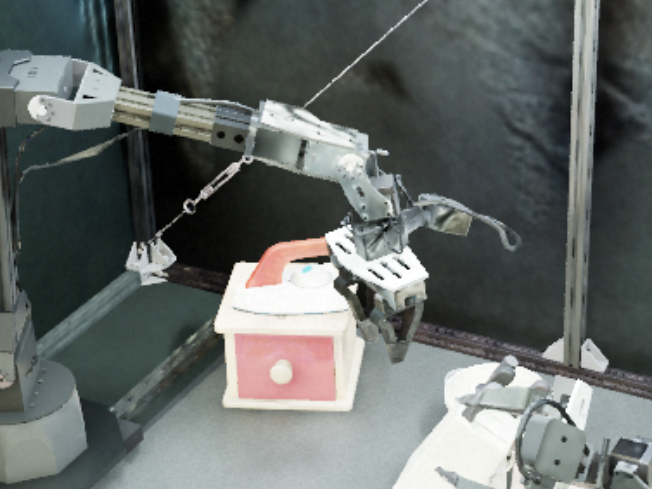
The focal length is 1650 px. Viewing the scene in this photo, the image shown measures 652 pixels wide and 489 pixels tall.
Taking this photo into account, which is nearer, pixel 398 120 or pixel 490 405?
pixel 490 405

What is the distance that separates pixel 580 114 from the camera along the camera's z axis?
177.6 centimetres

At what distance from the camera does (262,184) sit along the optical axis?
2063mm

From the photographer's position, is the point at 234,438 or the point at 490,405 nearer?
the point at 490,405

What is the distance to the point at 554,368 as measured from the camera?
1.944 meters

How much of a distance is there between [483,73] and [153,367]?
21.09 inches

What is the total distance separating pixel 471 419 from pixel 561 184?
343 mm

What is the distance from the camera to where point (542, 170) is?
1.855m

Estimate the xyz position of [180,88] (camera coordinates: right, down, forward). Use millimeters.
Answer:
(-178, -191, 2058)

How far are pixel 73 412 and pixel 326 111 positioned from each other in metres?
0.475

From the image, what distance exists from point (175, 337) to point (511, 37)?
0.577 m

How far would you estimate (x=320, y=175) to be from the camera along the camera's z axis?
1.621 metres

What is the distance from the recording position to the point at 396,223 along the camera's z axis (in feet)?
5.477

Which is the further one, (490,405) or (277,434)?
(277,434)

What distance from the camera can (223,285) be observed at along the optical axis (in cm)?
213.5

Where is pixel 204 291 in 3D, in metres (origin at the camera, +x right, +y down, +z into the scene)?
(-0.157, 0.061, 2.155)

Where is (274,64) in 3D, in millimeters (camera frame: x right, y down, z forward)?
(-61, -213, 1972)

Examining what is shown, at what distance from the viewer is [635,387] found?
1.899 m

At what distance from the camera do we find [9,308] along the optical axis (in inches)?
66.94

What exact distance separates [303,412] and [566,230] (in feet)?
1.201

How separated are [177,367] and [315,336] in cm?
20.2
